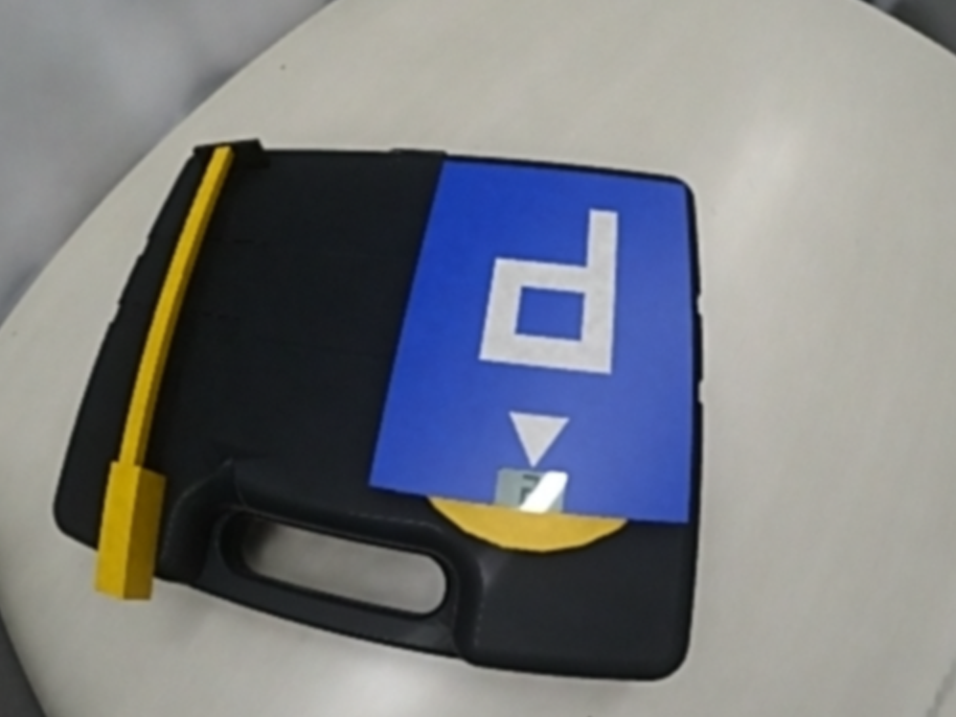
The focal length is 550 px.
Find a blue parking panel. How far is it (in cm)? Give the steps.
Location: (595, 366)
Edge pixels: (397, 345), (692, 375)
Apparent size = √((692 - 397)² + (375 - 345)²) = 297 px
Actual size ≈ 10.6 cm
Distance from the camera = focal length · actual size / apparent size = 550 · 10.6 / 297 = 19.6 cm
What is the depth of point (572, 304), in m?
0.200
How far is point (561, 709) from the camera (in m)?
0.186
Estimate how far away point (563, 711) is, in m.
0.185
